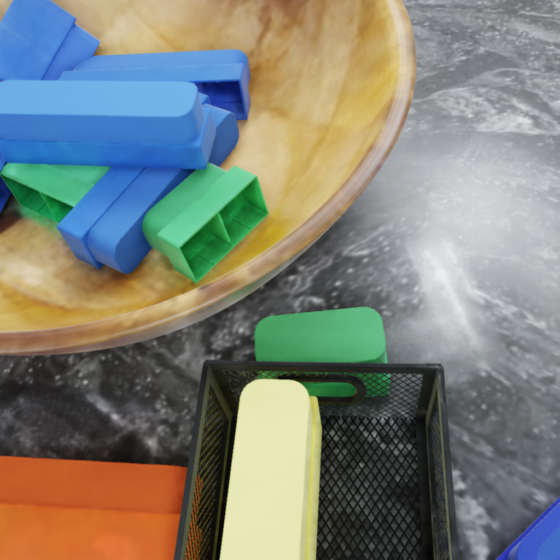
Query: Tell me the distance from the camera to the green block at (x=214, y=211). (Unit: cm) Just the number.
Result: 33.5
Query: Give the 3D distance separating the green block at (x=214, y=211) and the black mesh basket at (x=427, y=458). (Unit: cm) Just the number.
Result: 16.6
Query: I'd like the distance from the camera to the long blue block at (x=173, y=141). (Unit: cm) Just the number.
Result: 34.3
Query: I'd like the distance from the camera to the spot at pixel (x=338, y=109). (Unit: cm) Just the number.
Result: 37.1
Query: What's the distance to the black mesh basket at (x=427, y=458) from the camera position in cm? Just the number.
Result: 28.5
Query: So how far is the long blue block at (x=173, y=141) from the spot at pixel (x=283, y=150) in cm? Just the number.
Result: 8.3
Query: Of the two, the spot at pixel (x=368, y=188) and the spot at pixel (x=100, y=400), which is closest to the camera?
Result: spot at pixel (x=100, y=400)
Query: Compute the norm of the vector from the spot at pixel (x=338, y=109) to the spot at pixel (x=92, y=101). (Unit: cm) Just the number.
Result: 14.2
